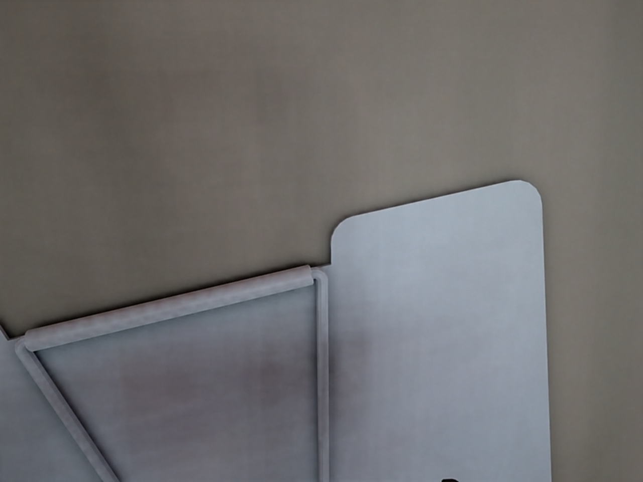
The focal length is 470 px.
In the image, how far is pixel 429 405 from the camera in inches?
5.82

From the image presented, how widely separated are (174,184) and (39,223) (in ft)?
0.11

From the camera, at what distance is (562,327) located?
0.15 meters

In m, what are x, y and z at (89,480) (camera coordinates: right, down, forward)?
(-0.066, 0.068, 0.134)

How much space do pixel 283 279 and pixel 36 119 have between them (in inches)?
2.70

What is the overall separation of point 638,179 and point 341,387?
0.11m

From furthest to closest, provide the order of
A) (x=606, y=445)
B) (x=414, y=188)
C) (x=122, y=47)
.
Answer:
(x=606, y=445) → (x=414, y=188) → (x=122, y=47)

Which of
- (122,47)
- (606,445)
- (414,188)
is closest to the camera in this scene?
(122,47)

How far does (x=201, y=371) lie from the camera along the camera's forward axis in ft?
0.43

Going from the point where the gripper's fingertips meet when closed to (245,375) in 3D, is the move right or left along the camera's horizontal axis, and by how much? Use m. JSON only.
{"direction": "left", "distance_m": 0.022}

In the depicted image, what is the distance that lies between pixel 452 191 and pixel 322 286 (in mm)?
45

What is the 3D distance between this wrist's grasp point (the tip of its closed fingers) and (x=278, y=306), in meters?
0.05

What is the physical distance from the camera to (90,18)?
0.344 ft

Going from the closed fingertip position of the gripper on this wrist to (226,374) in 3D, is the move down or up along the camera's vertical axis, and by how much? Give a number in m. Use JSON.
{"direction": "up", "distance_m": 0.020}

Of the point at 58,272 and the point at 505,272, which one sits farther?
the point at 505,272

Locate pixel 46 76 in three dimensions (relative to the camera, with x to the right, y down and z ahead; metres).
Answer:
(-0.062, -0.037, 0.107)

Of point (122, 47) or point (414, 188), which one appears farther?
point (414, 188)

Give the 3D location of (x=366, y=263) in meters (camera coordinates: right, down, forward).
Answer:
(0.013, 0.006, 0.131)

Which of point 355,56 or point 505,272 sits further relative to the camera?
point 505,272

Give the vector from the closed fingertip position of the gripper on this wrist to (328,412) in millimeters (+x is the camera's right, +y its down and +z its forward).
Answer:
(1, -6, 40)

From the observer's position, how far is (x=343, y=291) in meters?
0.13

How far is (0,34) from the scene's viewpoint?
103mm

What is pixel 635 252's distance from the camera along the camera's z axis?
14.9cm

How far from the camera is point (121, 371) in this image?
12.7 centimetres

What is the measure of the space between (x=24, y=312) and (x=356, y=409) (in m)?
0.10

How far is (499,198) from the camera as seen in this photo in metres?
0.13

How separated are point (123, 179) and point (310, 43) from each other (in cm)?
5.6
